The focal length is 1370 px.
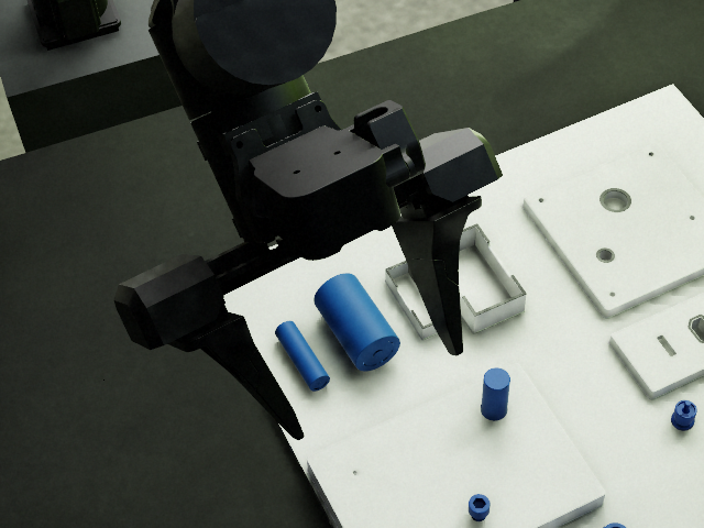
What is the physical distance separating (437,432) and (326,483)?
0.076 metres

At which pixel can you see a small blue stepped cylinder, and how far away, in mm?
(682, 417), 842 mm

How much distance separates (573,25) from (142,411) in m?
0.462

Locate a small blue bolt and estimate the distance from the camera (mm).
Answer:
(482, 502), 803 mm

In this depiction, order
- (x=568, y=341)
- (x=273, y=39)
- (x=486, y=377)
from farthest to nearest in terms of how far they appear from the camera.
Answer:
(x=568, y=341)
(x=486, y=377)
(x=273, y=39)

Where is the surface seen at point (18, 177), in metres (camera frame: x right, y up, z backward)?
(-0.245, 0.063, -1.006)

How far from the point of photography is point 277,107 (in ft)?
2.018

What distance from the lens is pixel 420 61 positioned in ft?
3.485

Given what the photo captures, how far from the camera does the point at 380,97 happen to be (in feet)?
3.415

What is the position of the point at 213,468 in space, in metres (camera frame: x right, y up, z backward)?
(-0.086, -0.127, -0.858)

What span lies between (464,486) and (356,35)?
5.118 feet

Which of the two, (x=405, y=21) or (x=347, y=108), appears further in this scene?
(x=405, y=21)

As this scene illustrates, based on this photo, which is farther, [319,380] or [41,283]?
[41,283]

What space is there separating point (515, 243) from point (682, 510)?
8.70 inches

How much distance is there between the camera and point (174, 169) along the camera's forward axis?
1005 millimetres

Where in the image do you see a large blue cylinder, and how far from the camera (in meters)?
[349,304], 0.880 meters

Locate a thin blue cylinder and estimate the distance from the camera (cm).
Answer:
(297,350), 88.2 cm

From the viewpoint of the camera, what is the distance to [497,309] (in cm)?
89.3

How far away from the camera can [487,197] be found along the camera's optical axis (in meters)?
0.971

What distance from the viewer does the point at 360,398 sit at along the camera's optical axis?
876 mm

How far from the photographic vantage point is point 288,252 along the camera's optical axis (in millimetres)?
643
